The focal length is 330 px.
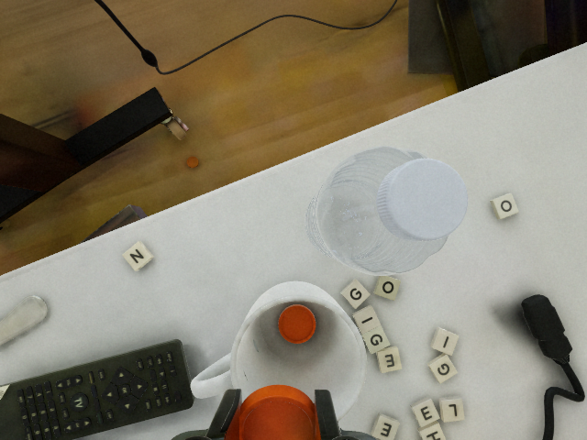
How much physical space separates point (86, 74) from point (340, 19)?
730 mm

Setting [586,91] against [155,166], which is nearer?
[586,91]

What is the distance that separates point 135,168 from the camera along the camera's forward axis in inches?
35.96

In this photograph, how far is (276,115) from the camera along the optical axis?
0.929m

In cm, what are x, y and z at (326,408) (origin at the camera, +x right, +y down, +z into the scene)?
(1.2, 6.8, 11.9)

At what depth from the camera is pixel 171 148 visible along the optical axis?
91.8 centimetres

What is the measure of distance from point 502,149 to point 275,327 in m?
0.266

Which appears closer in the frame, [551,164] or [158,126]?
[551,164]

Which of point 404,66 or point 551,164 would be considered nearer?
point 551,164

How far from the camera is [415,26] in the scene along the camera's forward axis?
3.085ft

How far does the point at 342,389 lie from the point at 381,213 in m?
0.149

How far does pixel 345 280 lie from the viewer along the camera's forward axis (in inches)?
11.81

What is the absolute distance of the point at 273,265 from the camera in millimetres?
299

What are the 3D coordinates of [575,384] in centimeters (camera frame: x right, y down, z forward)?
(24.6, 14.4, 28.9)

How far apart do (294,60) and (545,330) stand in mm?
876

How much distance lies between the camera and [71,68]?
921 millimetres

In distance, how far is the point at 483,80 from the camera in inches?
34.67
